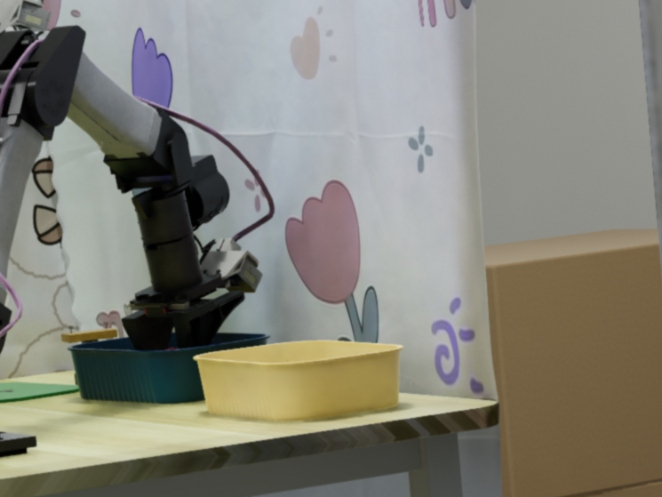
the small stand seen at (97, 336) to the yellow storage box seen at (313, 387) straight line: 65 centimetres
shallower of the yellow storage box seen at (313, 387) and the flat green slab seen at (35, 389): the yellow storage box
the small stand seen at (97, 336) depth (from camera): 426 centimetres
the point at (565, 262) camera depth: 564 centimetres
estimated 3D distance, the flat green slab seen at (35, 389) to the point at (262, 422): 61 centimetres
more distant: the point at (574, 392) or the point at (262, 422): the point at (574, 392)
nearer item, the point at (202, 190) vs the point at (193, 450): the point at (193, 450)
the point at (166, 216) distance to camera: 397 centimetres
